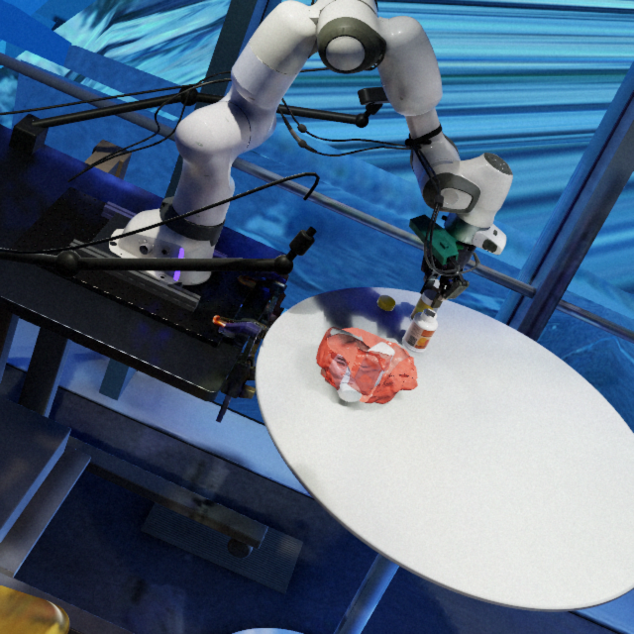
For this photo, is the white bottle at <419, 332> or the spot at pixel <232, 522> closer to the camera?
the white bottle at <419, 332>

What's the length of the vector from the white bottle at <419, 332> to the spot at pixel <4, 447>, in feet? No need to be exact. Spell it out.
four feet

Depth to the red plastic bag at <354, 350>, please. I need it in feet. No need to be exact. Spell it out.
nine feet

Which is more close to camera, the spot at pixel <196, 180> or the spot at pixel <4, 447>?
the spot at pixel <196, 180>

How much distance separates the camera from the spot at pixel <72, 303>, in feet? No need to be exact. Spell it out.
eight feet

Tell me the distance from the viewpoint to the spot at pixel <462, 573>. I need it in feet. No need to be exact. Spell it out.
eight feet

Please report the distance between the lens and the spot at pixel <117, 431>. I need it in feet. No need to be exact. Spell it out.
thirteen feet

